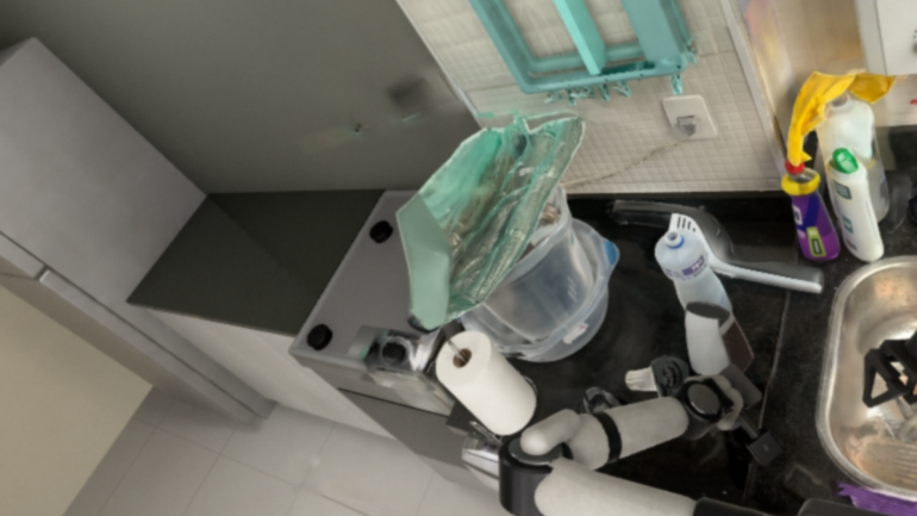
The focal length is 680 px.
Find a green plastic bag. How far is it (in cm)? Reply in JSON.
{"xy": [459, 269], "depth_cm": 124.1}
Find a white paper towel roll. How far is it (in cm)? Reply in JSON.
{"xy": [507, 393], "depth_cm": 134.7}
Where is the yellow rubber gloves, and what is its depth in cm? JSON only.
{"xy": [803, 119], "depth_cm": 118.9}
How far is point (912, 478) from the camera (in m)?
1.093
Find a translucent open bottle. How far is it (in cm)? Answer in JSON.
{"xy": [675, 259], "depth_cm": 121.9}
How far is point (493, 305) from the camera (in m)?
1.361
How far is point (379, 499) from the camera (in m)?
2.627
